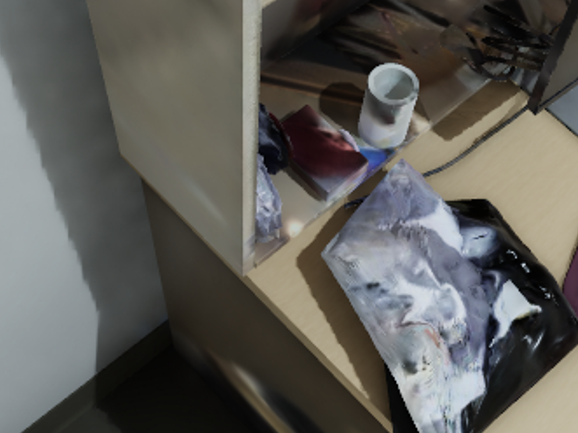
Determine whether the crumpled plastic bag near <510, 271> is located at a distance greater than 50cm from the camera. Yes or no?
yes

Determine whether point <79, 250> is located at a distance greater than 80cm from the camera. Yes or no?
yes

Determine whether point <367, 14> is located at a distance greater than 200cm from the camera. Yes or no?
no

